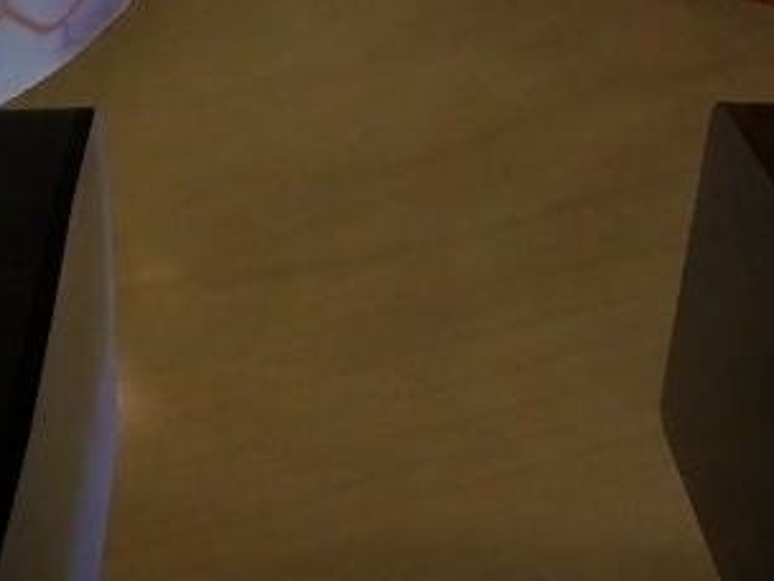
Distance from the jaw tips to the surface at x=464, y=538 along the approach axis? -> approx. 5.7 in
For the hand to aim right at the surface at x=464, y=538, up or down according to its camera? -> down
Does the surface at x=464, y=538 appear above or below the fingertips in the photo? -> below
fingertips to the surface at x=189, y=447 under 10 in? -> yes
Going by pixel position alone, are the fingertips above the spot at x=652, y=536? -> yes
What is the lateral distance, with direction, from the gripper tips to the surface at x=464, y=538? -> right by 1.4 in
